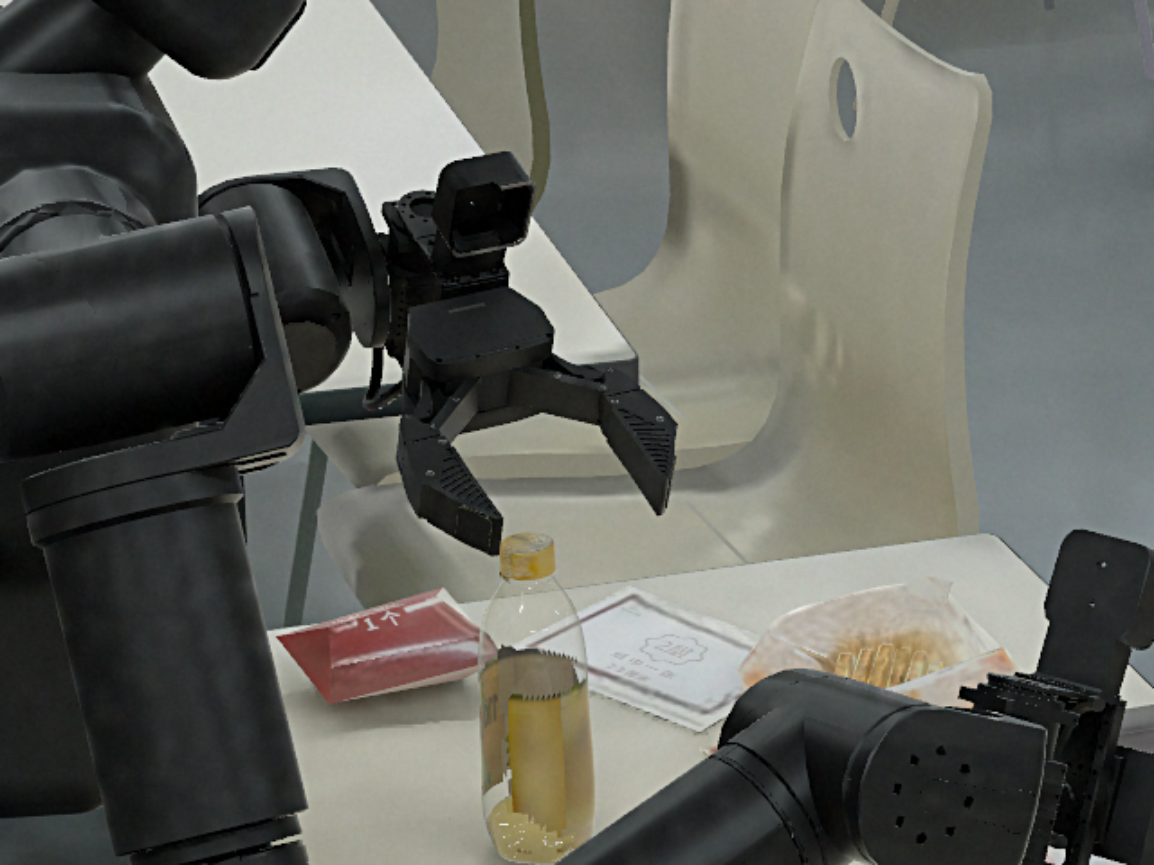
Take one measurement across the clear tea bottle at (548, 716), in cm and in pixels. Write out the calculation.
Physical size ≈ 6.1 cm
Edge pixels: (479, 720), (589, 714)
Size in the image = √((589 − 479)² + (720 − 714)²) = 110 px
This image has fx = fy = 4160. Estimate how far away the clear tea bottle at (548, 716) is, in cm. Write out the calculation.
Depth = focal length × physical size ÷ size in the image = 4160 × 6.1 ÷ 110 = 230.7 cm
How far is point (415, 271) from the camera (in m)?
2.40
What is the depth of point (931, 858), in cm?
182.7
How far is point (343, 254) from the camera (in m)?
2.46
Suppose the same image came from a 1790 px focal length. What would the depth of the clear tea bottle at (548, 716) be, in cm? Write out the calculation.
Depth = focal length × physical size ÷ size in the image = 1790 × 6.1 ÷ 110 = 99.3 cm
